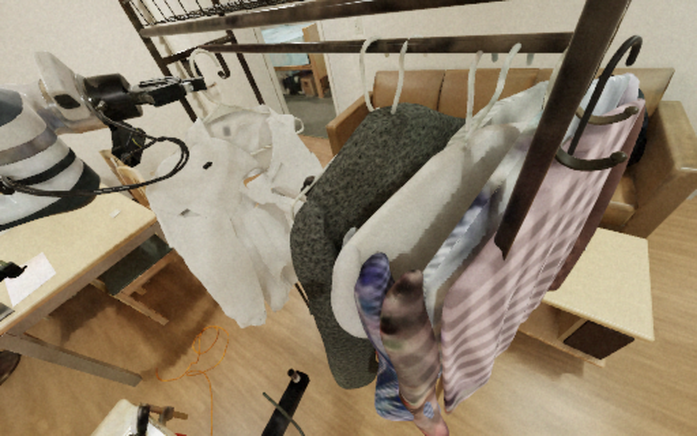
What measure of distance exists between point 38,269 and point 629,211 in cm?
289.8

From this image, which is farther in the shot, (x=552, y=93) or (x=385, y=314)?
(x=385, y=314)

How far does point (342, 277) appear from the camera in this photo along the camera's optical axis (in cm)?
34.4

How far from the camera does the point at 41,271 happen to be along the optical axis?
1192 millimetres

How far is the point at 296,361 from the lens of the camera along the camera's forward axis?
1448mm

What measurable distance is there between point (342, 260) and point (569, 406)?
147.9 cm

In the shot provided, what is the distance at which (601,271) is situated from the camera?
3.425 feet

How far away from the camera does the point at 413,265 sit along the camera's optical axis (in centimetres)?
41.3

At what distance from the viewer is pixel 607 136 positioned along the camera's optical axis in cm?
31.5

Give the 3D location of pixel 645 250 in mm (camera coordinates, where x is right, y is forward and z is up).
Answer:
(1269, 1074, -136)

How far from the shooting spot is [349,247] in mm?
322

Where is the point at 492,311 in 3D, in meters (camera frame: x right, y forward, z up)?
(0.226, 0.396, -0.147)

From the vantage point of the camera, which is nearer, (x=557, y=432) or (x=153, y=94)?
(x=153, y=94)

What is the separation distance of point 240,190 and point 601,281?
138.8cm

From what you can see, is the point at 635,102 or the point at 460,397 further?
the point at 460,397

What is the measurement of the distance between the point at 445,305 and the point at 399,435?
1233 mm

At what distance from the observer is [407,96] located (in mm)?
2042
